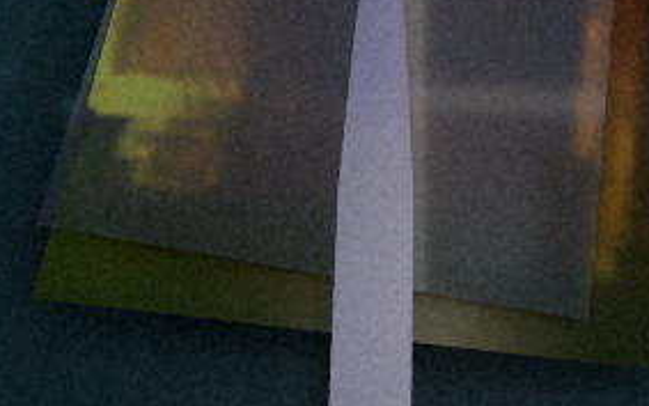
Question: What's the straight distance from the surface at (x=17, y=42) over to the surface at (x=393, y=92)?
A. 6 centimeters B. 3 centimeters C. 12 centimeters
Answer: C. 12 centimeters

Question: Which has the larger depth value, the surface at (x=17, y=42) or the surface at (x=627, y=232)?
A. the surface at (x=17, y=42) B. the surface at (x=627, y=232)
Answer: A. the surface at (x=17, y=42)

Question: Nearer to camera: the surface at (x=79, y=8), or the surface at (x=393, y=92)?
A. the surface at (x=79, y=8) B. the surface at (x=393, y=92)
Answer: B. the surface at (x=393, y=92)

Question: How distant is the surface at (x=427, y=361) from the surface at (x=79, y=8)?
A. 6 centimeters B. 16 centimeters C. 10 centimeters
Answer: C. 10 centimeters

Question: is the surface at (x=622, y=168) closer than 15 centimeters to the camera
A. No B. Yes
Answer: A. No

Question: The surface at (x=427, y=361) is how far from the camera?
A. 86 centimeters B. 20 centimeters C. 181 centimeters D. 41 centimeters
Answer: B. 20 centimeters

